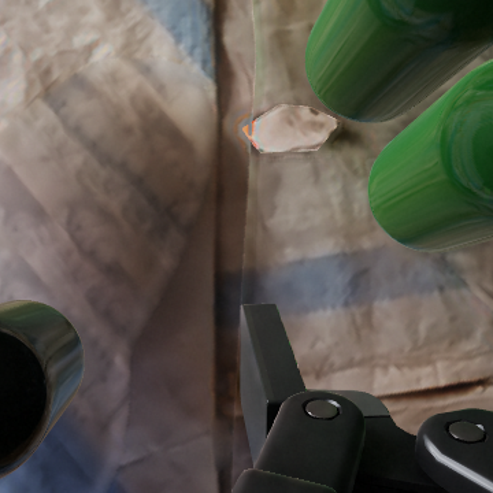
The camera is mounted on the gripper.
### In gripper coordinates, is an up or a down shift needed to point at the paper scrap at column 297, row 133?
down

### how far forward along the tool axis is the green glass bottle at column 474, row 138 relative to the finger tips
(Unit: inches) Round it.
approximately 6 in

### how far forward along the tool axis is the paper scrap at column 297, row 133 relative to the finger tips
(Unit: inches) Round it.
approximately 12 in

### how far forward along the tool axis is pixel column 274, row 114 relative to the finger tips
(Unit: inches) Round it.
approximately 13 in

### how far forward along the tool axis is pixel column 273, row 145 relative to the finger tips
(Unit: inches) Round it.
approximately 12 in

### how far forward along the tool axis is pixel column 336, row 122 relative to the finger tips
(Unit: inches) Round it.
approximately 12 in

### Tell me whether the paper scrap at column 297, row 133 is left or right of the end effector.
right

